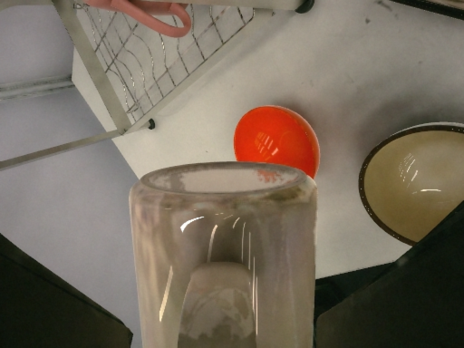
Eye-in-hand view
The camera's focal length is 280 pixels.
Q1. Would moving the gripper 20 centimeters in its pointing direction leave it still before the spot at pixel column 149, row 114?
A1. Yes.

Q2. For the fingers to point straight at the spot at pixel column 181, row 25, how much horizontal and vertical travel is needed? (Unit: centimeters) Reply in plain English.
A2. Adjust 7.3 centimeters left and 25.2 centimeters up.

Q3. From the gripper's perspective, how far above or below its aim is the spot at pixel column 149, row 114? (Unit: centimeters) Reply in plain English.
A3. The spot at pixel column 149, row 114 is 12.4 centimeters up.

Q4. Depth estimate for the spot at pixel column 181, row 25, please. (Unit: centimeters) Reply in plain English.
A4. Looks like 41.5 centimeters.

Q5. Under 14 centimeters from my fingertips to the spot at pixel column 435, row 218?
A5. No.

